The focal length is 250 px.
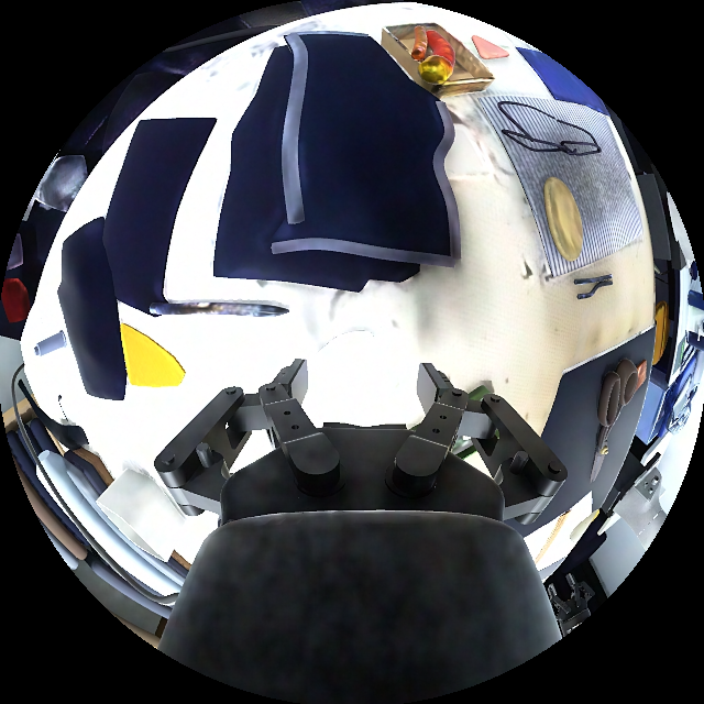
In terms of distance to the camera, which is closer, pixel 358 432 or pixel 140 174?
pixel 358 432

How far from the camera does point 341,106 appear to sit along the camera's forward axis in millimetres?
109

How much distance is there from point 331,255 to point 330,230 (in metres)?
0.02

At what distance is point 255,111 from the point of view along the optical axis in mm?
113

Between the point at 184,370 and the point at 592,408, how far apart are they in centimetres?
46.8

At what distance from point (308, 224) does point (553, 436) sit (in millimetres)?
332

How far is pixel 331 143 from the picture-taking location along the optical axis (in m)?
0.12

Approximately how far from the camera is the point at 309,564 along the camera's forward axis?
0.064ft

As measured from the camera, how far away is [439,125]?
0.365 feet

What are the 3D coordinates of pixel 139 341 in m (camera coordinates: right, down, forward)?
(-0.218, -0.011, 0.184)

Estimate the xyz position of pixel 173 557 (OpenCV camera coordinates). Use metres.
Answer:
(-0.504, 0.578, 0.380)

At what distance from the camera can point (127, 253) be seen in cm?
15.3

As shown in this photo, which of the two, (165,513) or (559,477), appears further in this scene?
(165,513)

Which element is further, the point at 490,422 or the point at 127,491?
the point at 127,491

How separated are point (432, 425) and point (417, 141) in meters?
0.17

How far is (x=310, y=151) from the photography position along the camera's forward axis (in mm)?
123

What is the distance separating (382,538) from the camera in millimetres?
23
